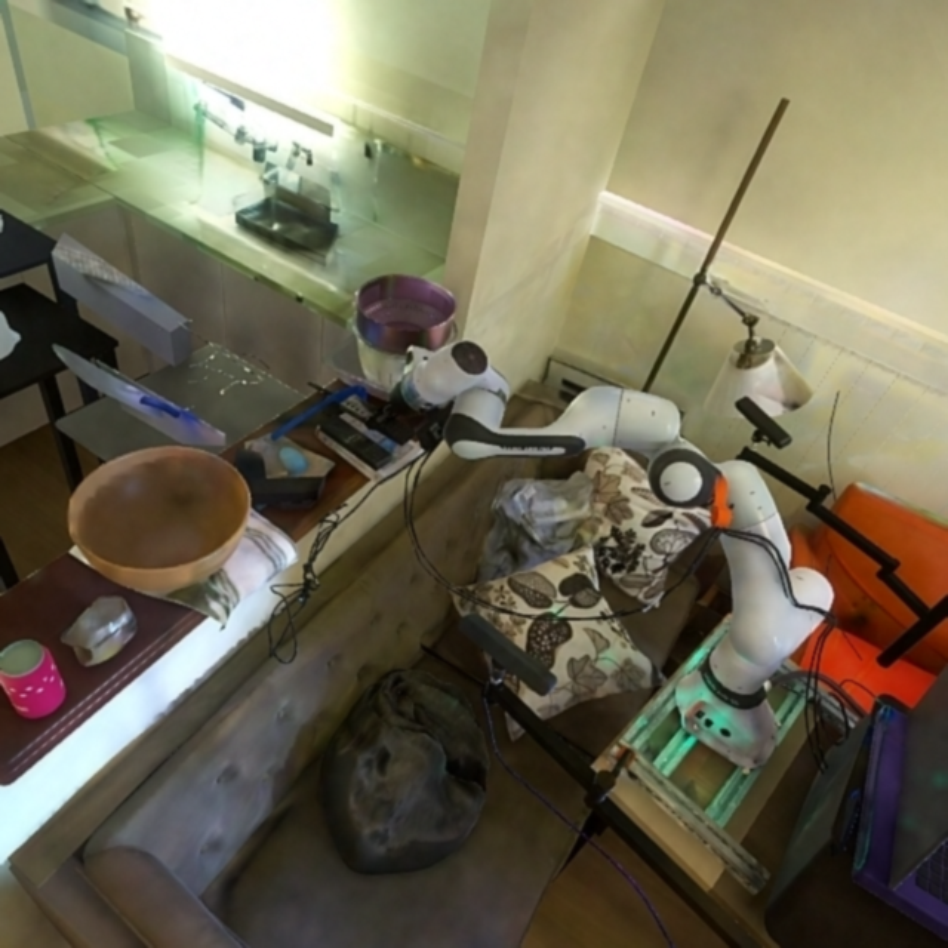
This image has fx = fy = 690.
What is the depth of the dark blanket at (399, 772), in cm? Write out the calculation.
Physical size ≈ 38.1 cm
Endpoints: (319, 772), (487, 772)
Size in pixels = 487 - 319 = 168 px
Distance = focal length * physical size / size in pixels = 690 * 38.1 / 168 = 156.5 cm
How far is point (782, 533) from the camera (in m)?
1.232
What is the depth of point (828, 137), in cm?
178.6
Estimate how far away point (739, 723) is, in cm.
139.3
